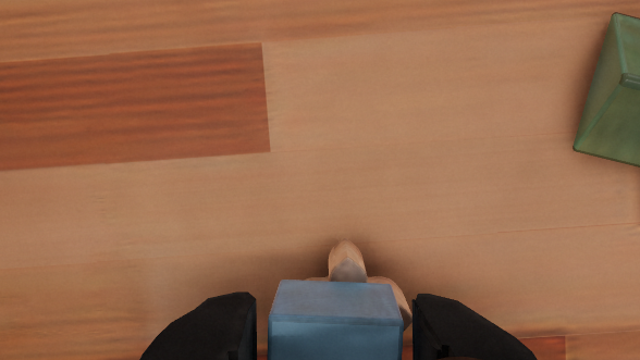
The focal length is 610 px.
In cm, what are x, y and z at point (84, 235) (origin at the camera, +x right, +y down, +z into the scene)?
(-7.0, 1.7, 18.1)

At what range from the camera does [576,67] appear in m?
0.175

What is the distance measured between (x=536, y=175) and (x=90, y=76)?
0.132 m

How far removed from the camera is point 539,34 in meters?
0.174

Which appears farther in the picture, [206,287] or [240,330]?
[206,287]

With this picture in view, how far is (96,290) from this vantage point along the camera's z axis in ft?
0.601

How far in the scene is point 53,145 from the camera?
179 millimetres

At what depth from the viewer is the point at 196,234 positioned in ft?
0.594

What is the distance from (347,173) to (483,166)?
0.040m

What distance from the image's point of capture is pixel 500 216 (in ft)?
0.589

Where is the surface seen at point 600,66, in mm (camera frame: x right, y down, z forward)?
(79, -32, 171)

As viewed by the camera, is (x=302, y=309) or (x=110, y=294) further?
(x=110, y=294)

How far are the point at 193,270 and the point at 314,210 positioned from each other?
40 mm

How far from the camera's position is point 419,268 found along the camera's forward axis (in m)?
0.182

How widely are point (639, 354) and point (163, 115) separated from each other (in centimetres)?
15.9

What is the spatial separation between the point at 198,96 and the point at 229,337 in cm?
8.1

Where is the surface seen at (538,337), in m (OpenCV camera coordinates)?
(0.066, 0.048, 0.184)

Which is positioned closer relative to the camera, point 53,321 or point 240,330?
point 240,330

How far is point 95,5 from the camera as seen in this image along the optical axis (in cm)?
17.4

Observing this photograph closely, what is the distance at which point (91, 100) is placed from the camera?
0.581ft

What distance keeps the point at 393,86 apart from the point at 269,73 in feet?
0.118
